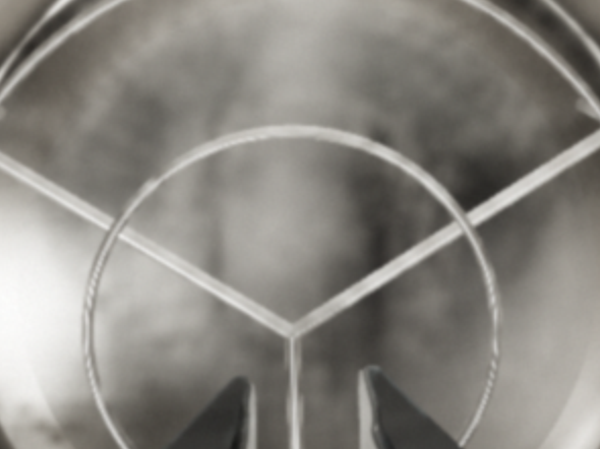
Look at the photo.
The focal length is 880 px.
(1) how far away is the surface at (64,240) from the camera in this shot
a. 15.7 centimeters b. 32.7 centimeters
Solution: a
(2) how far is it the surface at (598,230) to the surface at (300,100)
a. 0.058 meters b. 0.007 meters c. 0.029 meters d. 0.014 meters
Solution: a
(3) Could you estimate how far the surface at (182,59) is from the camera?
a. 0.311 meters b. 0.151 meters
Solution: b
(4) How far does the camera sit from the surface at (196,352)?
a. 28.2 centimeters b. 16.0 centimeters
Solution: b
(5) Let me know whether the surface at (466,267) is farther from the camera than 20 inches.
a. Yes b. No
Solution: b
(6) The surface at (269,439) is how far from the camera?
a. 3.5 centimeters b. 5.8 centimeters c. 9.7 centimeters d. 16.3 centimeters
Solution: d
